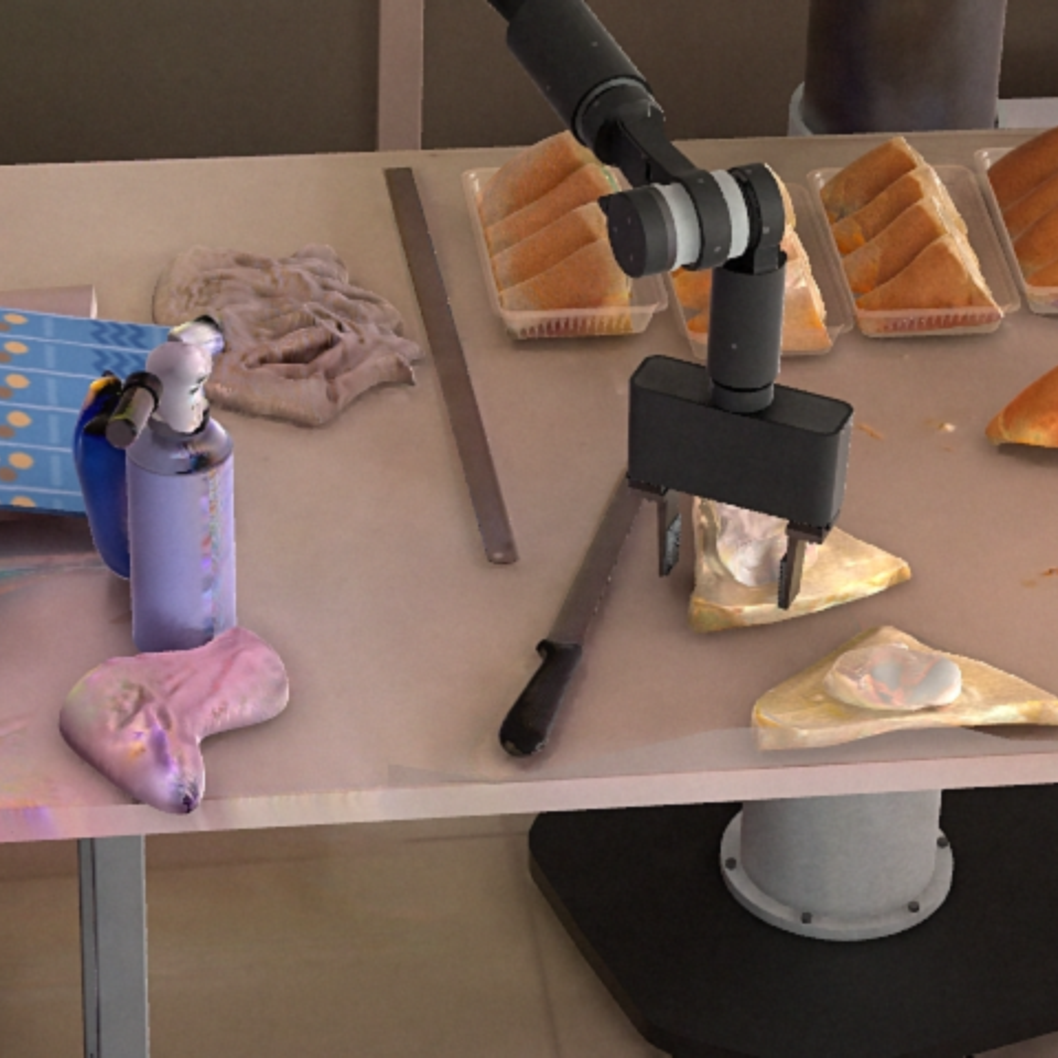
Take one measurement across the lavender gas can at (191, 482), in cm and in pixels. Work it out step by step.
Actual size ≈ 6.8 cm
Opposite edges: (127, 489), (233, 479)
Size in the image = sqrt((233 - 127)^2 + (489 - 479)^2) = 106 px
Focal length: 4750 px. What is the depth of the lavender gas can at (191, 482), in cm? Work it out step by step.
Depth = focal length * actual size / size in the image = 4750 * 6.8 / 106 = 304.7 cm
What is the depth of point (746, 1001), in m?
4.186
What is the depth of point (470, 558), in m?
3.227
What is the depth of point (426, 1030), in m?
4.201
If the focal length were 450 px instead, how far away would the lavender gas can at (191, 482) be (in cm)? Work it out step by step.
Depth = focal length * actual size / size in the image = 450 * 6.8 / 106 = 28.9 cm
